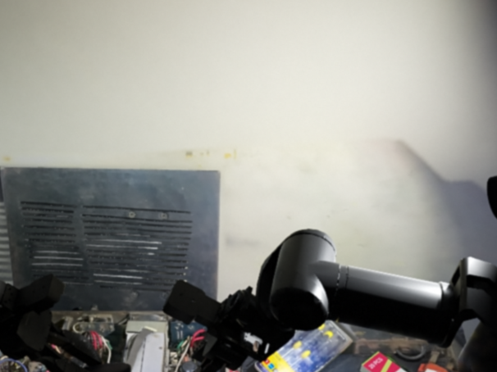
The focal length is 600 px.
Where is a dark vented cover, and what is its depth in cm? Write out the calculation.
Position in the image: (75, 188)
Edges: (8, 238), (218, 241)
Size in the image = sqrt((218 - 8)**2 + (241 - 238)**2) = 210 px
Physical size ~ 45.5 cm
Distance = focal length * physical size / size in the image = 600 * 45.5 / 210 = 130.0 cm
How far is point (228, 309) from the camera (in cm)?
82.7
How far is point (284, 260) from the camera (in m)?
0.778
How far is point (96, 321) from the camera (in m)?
1.299
